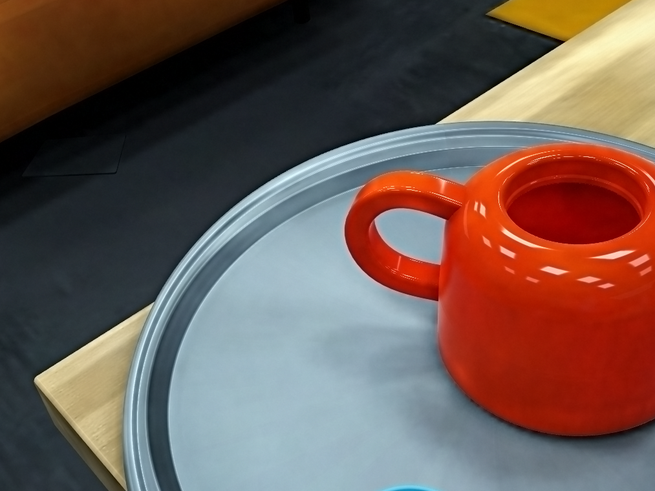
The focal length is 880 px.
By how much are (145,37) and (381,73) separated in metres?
0.57

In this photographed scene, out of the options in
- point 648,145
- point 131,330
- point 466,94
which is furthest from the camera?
point 466,94

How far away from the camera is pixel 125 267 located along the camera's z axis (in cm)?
162.1

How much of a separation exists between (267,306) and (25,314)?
4.035 feet

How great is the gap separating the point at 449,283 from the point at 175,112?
1.75 metres

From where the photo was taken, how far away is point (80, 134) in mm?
1994

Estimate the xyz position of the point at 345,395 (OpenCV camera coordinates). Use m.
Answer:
(0.008, 0.066, 0.388)

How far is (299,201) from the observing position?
0.49 metres

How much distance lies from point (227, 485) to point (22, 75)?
4.718 ft

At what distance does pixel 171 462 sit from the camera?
1.213 feet

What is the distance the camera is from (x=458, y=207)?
1.155ft

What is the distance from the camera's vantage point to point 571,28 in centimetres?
210.7

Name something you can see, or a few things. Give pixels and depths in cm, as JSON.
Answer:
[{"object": "orange teapot", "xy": [534, 336], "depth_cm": 32.6}]

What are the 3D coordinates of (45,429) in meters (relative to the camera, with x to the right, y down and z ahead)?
(-0.436, 0.284, 1.349)

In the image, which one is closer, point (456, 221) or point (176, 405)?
point (456, 221)

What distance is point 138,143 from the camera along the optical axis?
1.94 metres

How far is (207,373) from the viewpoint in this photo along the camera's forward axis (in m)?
0.41

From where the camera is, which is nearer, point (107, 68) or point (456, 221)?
point (456, 221)
